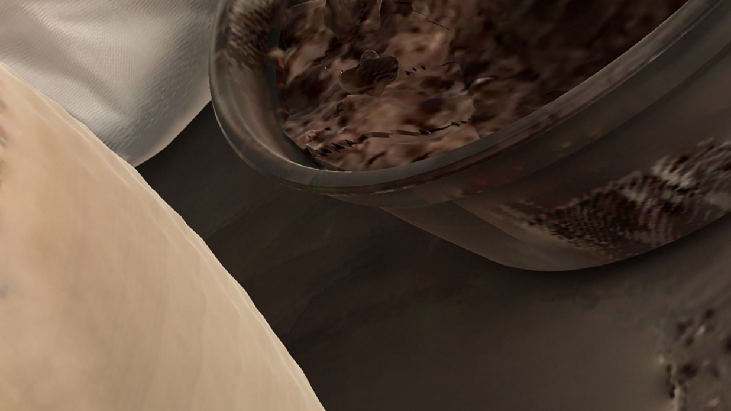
Which is more close to camera, the round soil container seen at (x=573, y=185) or point (x=48, y=104)? Point (x=48, y=104).
What is the depth value of the soil clod seen at (x=348, y=10)? Round it. Say it as you would aloud. Forty-nine centimetres.
For my depth test, please say which of point (x=532, y=162) and point (x=71, y=389) is the farther object. Point (x=532, y=162).
